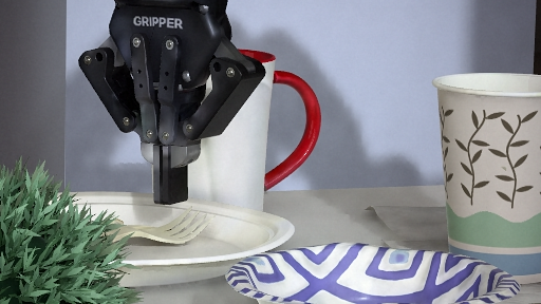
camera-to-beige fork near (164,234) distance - 4.2 ft
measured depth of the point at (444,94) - 3.8 ft
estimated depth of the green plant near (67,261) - 2.5 ft
